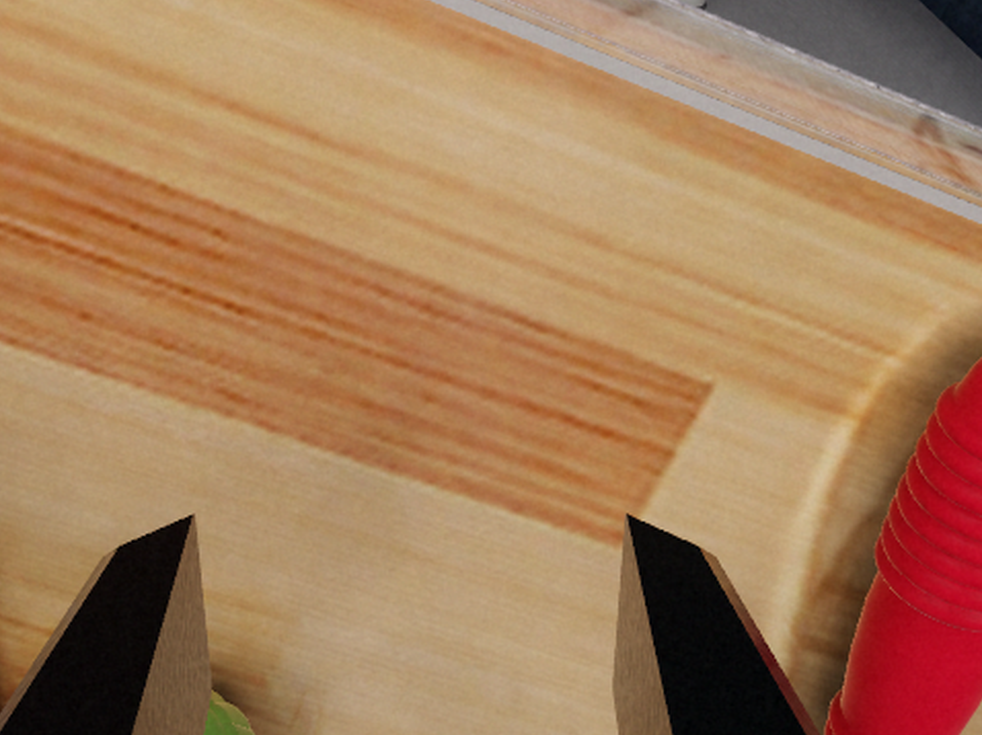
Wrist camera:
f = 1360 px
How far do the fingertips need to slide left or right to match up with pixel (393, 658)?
Left 0.004 m.
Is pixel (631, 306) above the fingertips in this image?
Yes.
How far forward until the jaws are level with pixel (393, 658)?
0.052 m.
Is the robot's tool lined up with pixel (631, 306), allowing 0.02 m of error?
No.
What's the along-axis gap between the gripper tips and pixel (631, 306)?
0.052 m.
